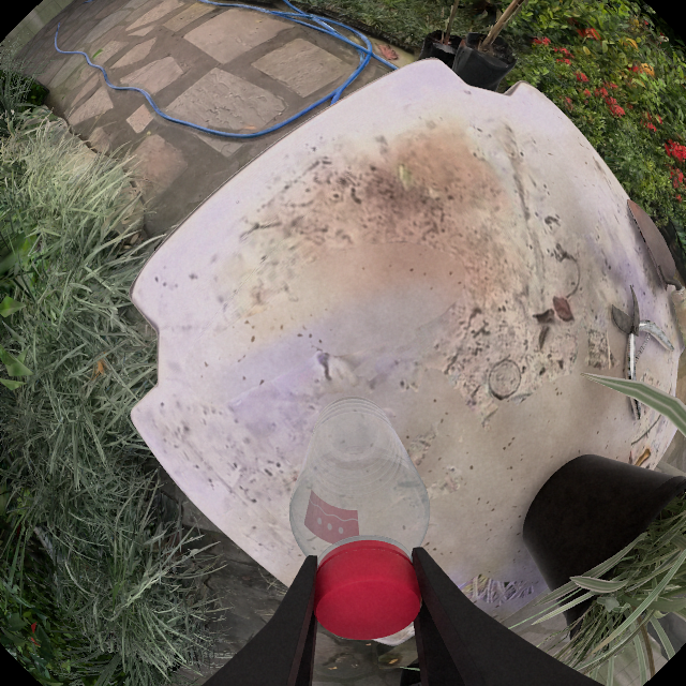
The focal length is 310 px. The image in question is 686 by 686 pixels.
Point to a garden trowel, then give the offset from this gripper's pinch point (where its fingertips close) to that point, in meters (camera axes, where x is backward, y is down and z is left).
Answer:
[655,238], offset (-0.187, -0.225, -0.446)

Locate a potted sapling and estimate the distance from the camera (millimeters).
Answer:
(470, 64), 708 millimeters

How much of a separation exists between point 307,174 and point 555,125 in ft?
1.11

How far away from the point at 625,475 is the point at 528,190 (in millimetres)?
317

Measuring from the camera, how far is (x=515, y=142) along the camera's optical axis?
0.28 meters

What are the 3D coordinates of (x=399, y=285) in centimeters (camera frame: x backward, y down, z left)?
(-28.3, -5.3, -5.2)

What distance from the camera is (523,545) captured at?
290mm

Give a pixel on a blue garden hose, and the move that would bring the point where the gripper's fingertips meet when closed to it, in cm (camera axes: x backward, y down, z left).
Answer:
(304, 14), offset (-79.5, -161.3, 18.5)

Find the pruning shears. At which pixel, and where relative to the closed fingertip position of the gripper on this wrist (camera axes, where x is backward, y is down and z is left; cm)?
(623, 319), offset (-19.0, -10.2, -33.8)

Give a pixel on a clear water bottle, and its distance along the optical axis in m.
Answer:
(356, 441), 0.136 m

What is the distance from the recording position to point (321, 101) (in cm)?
92.7

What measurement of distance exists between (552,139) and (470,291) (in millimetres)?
254

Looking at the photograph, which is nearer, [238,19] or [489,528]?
[489,528]

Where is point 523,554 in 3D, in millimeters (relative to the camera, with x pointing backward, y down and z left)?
(-290, 271, -231)

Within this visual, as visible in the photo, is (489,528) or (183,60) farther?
(183,60)

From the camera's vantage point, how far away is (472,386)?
0.935 ft

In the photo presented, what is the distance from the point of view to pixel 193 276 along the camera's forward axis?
0.929 feet

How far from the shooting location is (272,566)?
0.954 ft

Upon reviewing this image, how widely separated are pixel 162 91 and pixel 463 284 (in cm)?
158.9

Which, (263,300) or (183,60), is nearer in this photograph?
(263,300)

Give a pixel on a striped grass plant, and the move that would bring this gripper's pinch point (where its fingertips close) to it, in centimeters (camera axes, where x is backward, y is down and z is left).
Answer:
(609, 524), offset (-7.6, 7.8, -21.5)

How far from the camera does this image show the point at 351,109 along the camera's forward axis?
27.8 centimetres

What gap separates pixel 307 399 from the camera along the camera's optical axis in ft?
0.94
